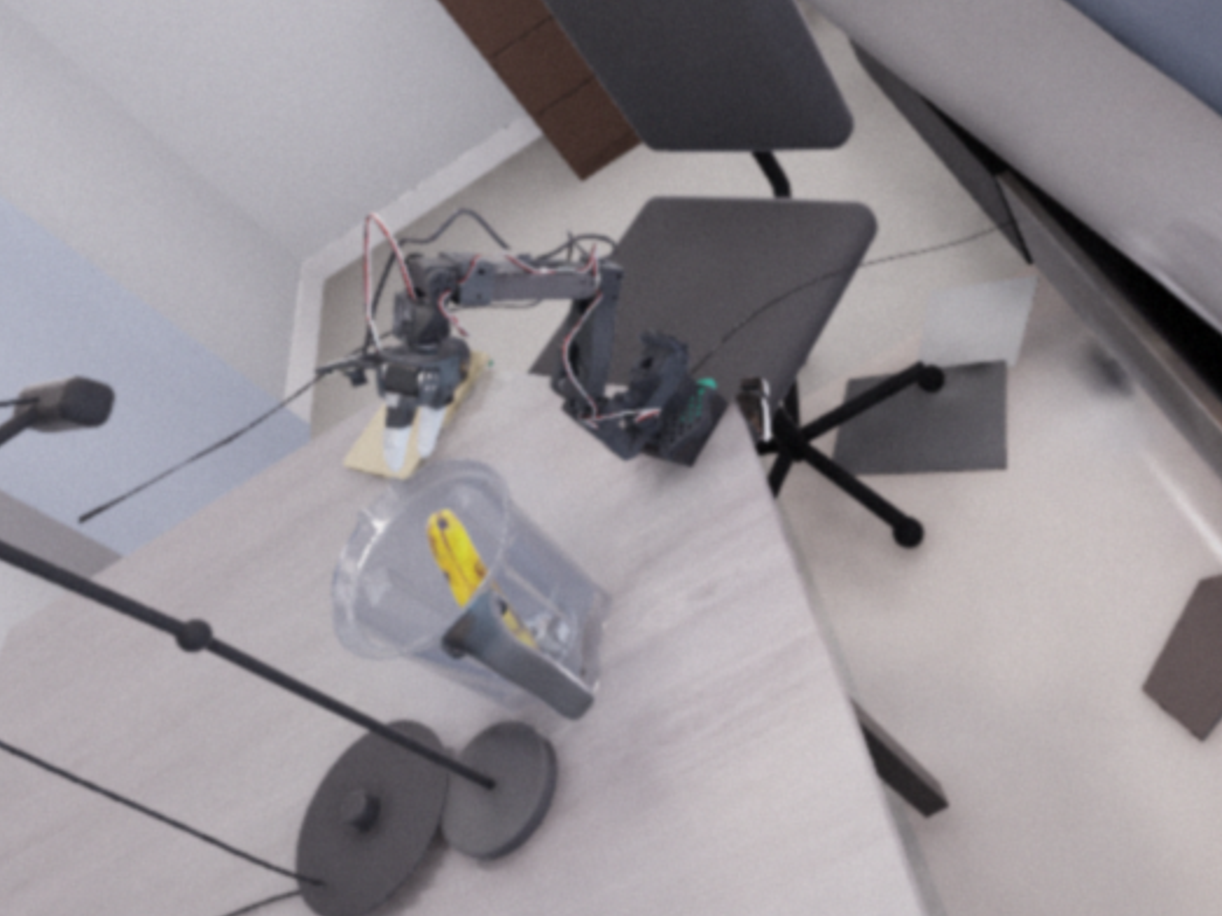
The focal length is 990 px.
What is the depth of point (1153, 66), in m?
1.620
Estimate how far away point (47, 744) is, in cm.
127.1
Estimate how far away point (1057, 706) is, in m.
1.439
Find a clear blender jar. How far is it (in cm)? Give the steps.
Pixel: (382, 608)
Endpoints: (353, 533), (604, 628)
Size in pixels = √((604 - 353)² + (628 - 533)²) = 268 px
True size ≈ 24.1 cm
Depth = focal length × true size / size in pixels = 990 × 24.1 / 268 = 89.0 cm
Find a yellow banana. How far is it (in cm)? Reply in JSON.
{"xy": [466, 568], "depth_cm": 89.8}
